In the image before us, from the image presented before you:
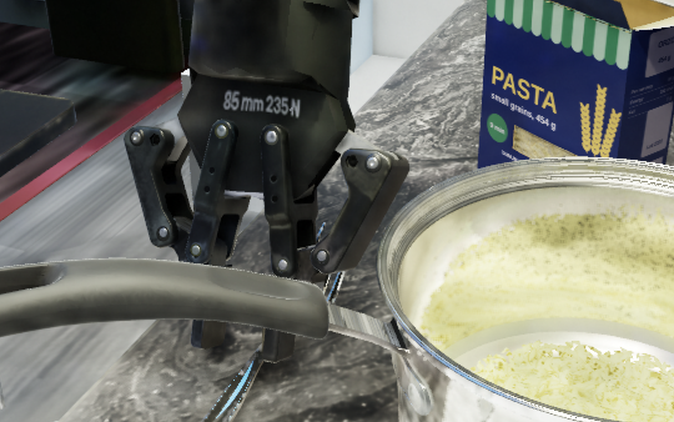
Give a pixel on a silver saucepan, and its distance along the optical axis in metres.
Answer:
(645, 294), 0.458 metres

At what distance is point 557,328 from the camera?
47.4cm

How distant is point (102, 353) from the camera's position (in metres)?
1.907

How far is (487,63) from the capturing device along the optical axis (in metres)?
0.610

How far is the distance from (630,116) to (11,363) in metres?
1.583

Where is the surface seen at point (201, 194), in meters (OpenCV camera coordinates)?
(-0.061, -0.008, 0.459)

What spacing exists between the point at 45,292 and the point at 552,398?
0.750 feet

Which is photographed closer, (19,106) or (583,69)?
(583,69)

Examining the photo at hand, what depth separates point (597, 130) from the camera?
551mm

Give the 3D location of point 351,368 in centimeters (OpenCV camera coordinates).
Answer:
(0.7, 7.4, 47.6)

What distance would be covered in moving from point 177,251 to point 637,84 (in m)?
0.252

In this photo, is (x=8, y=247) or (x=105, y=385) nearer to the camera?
(x=105, y=385)

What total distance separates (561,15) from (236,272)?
28.3 cm

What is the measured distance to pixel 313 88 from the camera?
1.452 feet

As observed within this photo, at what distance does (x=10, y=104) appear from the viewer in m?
0.975

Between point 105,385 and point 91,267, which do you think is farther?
point 105,385

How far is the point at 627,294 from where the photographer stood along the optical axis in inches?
18.17

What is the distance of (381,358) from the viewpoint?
1.583 feet
